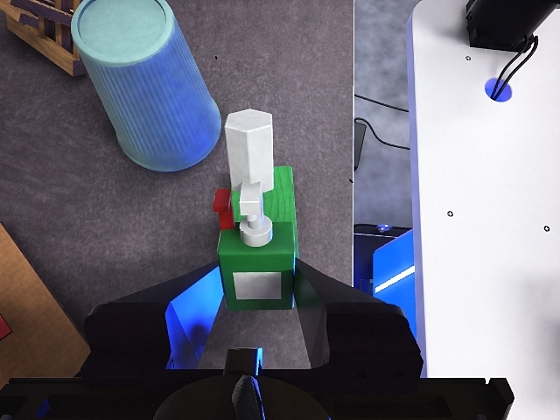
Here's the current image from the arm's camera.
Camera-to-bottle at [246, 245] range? 169 mm
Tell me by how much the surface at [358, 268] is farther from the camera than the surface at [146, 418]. 781 mm
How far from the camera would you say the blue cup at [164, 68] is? 197 mm
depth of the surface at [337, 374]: 111 mm
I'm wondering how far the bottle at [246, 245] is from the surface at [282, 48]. 226 mm
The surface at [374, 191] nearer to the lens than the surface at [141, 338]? no
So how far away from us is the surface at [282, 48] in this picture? 322 mm
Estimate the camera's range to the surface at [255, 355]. 106 mm
